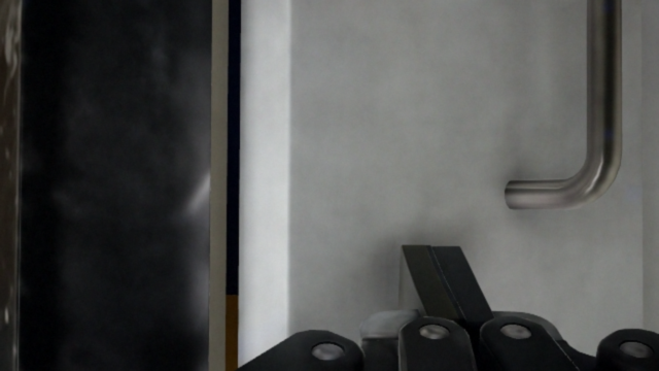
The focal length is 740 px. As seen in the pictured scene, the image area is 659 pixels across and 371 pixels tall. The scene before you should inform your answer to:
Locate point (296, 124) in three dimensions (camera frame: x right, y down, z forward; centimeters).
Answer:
(-0.7, -1.3, 15.5)

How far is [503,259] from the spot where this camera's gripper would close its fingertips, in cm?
4.0

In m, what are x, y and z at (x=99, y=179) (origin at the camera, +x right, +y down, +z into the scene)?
(-0.043, -0.001, 0.138)

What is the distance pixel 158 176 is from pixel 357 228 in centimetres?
4.6

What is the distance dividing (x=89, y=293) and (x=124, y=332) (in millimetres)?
11

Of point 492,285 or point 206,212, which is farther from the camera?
point 492,285

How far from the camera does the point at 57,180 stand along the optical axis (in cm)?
13.3

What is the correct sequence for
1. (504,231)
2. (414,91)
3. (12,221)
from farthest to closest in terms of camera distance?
(504,231) > (414,91) > (12,221)

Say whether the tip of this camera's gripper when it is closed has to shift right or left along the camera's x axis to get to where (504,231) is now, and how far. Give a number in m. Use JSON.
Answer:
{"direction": "right", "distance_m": 0.025}

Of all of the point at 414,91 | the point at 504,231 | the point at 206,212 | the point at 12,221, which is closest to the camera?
the point at 12,221

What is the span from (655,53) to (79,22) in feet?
0.835

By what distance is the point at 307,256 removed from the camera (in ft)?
0.514

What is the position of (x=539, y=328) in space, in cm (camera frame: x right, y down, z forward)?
(3.6, 2.4, 12.7)

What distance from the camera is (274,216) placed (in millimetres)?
156

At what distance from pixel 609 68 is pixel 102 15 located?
120mm

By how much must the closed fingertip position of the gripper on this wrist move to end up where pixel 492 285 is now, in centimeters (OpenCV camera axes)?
(2.1, 0.4, 2.7)

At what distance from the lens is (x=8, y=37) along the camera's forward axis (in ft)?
0.442

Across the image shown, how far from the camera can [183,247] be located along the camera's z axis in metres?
0.150

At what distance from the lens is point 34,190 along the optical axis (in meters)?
0.130

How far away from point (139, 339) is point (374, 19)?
87 millimetres

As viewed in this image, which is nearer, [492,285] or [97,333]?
[97,333]

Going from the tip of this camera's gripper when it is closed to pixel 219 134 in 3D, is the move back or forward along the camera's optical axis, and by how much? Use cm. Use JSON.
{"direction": "forward", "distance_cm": 2.0}

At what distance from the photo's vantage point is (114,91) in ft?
0.461

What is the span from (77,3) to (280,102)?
0.144 feet

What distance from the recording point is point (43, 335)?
0.131 m

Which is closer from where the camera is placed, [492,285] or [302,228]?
[302,228]

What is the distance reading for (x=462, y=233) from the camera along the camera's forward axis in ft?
0.628
